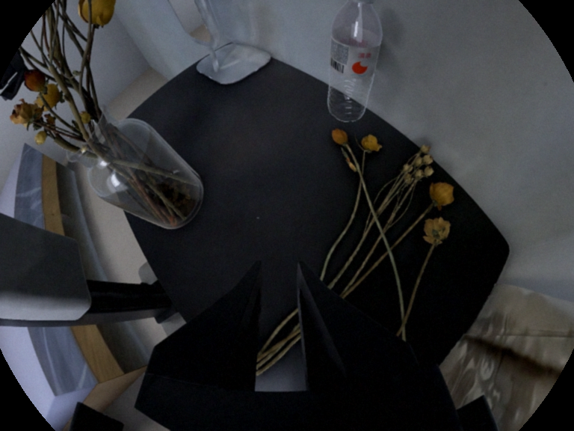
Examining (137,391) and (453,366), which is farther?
(137,391)

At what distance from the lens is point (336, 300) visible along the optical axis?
0.223ft

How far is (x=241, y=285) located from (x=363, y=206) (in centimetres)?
24.3

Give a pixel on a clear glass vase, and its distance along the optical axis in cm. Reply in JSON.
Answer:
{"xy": [110, 162], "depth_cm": 15.7}

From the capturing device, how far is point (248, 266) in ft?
0.913

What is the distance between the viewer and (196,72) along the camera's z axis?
0.422 metres

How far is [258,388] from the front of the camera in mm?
227

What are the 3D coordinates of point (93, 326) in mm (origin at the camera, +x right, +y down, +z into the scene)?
(-1000, 574, 705)

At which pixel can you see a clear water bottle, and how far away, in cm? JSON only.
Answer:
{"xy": [362, 32], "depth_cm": 16.8}

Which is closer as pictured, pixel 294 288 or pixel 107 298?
pixel 294 288

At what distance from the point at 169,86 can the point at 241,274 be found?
48.4 cm

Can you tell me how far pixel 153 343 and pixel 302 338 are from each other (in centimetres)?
132.5

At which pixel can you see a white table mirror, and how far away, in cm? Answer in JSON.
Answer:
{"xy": [248, 58], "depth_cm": 40.1}

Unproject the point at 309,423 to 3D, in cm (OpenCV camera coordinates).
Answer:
(0.4, 4.0, 2.8)

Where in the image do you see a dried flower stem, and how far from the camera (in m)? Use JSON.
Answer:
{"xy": [84, 133], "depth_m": 0.120}

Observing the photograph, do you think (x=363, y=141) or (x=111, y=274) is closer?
(x=363, y=141)

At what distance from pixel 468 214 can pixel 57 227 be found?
192.7 centimetres

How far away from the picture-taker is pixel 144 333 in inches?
37.57

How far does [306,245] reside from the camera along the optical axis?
279mm

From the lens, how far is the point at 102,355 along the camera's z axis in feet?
2.045

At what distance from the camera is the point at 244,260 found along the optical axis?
281 millimetres
